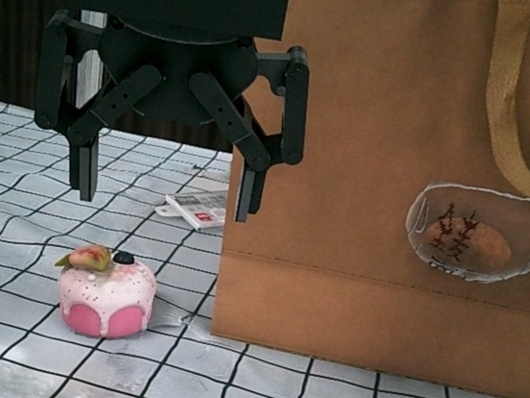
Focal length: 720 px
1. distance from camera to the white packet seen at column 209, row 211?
71.2 cm
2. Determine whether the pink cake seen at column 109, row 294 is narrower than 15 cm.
Yes
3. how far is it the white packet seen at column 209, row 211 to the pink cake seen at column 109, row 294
25.0 cm
